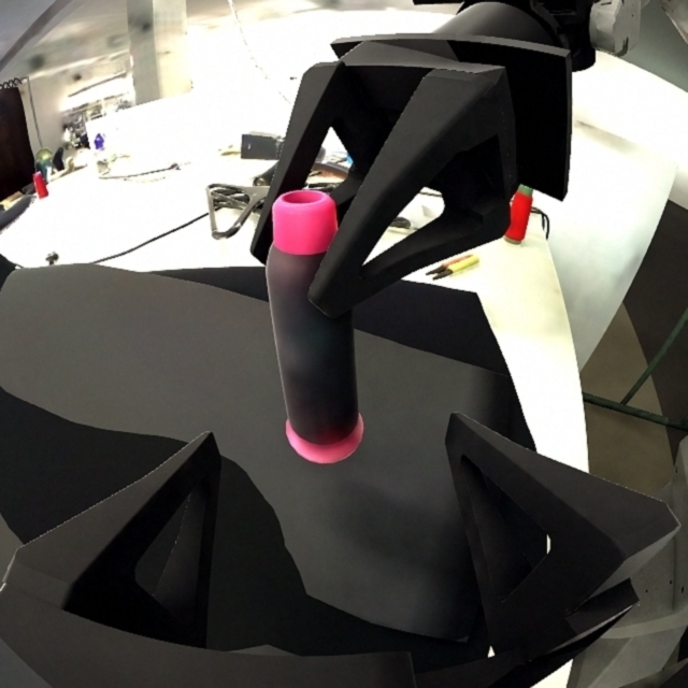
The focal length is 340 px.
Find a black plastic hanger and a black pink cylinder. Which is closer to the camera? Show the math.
Black plastic hanger: at (252, 190), depth ≈ 63.9 cm
Black pink cylinder: at (310, 340), depth ≈ 11.4 cm
Compare the depths: 11.4 < 63.9
Closer to the camera: black pink cylinder
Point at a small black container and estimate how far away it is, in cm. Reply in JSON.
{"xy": [258, 140], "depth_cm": 95.2}
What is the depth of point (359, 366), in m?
0.300
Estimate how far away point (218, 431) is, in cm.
23.7
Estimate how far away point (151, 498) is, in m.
0.062
